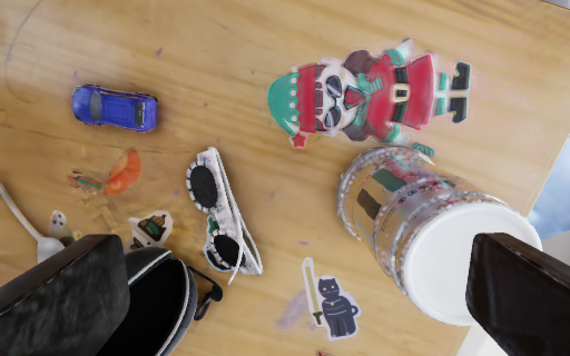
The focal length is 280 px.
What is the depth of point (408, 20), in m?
0.22
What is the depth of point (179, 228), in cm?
26.8
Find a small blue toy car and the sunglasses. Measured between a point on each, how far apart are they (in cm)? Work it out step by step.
Small blue toy car: pixel (104, 109), depth ~ 22.4 cm
Sunglasses: pixel (204, 193), depth ~ 24.3 cm
Offset in the image plane ~ 10.0 cm
Depth offset = 24.3 - 22.4 = 1.9 cm
Total distance = sqrt(offset in the image plane**2 + depth offset**2) = sqrt(10.0**2 + 1.9**2) = 10.2 cm
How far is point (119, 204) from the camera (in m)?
0.27
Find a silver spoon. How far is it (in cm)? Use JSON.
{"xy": [45, 246], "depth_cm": 27.4}
